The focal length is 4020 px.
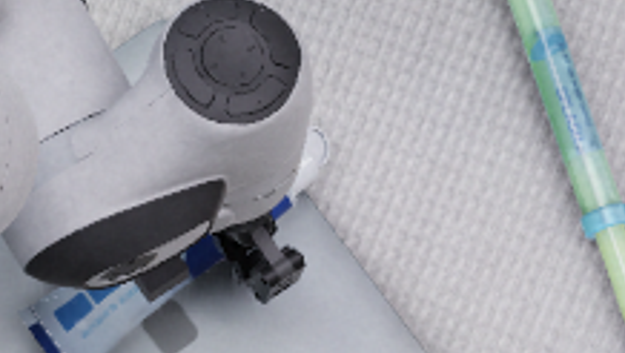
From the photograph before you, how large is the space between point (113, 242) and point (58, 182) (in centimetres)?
4.1

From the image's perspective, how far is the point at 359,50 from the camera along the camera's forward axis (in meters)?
2.390

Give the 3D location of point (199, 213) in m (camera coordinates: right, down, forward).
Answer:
(-0.057, 0.019, 2.033)

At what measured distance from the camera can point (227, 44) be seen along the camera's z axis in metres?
2.001

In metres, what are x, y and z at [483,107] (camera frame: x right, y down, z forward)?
(0.101, -0.041, 2.385)

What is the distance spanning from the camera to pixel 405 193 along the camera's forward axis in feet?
7.773

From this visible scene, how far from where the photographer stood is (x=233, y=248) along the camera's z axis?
88.76 inches

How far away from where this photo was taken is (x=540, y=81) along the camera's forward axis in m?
2.369

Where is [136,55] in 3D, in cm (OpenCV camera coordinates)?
(-10.4, -7.1, 236.7)

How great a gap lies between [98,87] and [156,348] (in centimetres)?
32.6

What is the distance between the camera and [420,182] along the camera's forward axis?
2.371 meters

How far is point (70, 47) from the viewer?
2033 mm

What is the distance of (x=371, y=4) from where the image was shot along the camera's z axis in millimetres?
2398

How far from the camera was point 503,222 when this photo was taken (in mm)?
2368
